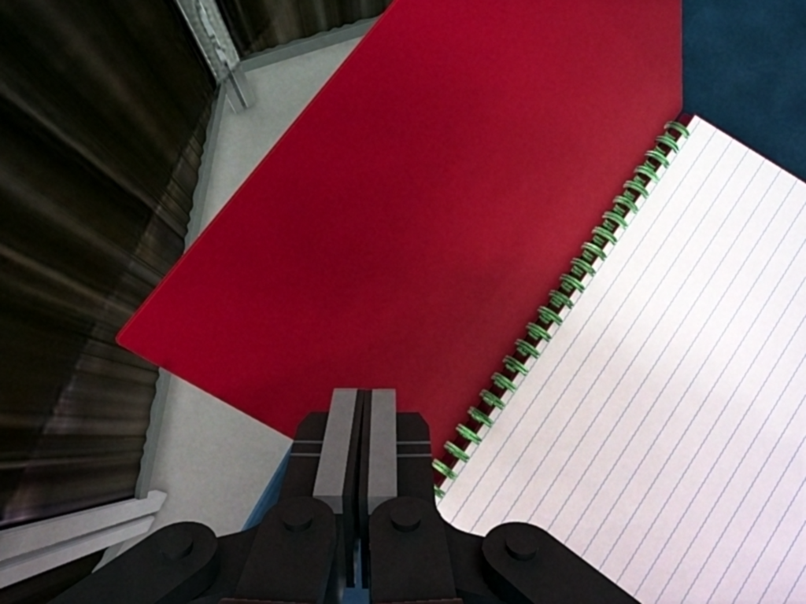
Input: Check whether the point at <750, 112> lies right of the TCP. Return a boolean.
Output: true
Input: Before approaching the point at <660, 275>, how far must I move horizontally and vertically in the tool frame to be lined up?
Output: 115 millimetres right, 21 millimetres down
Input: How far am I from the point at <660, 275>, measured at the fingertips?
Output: 183 millimetres
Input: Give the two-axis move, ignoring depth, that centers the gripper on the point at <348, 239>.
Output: 5 millimetres left, 32 millimetres up
